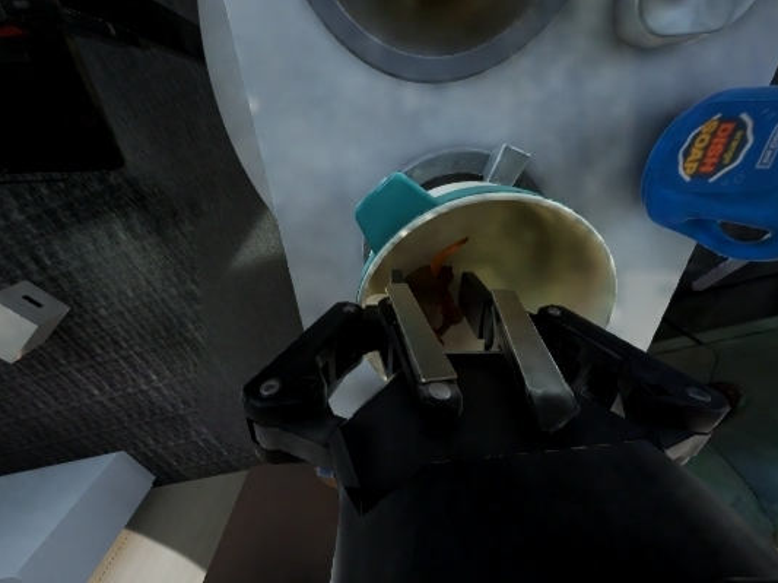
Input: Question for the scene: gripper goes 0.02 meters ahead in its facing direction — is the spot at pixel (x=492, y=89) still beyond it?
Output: Yes.
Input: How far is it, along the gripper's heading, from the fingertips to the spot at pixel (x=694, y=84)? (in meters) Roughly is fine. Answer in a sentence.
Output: Depth-wise, along the approach, the spot at pixel (x=694, y=84) lies in front of the fingers by 0.04 meters.
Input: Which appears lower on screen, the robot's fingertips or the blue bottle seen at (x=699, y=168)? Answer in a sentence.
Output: The robot's fingertips are lower in the image.
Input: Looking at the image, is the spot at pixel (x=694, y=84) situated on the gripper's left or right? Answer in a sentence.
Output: With the gripper as reference, the spot at pixel (x=694, y=84) sits to the right.
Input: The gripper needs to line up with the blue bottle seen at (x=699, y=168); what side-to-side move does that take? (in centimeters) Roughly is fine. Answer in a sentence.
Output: The lateral offset of the blue bottle seen at (x=699, y=168) from the gripper fingertips is 14 centimeters to the right.
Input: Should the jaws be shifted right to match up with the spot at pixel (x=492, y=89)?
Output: Yes.
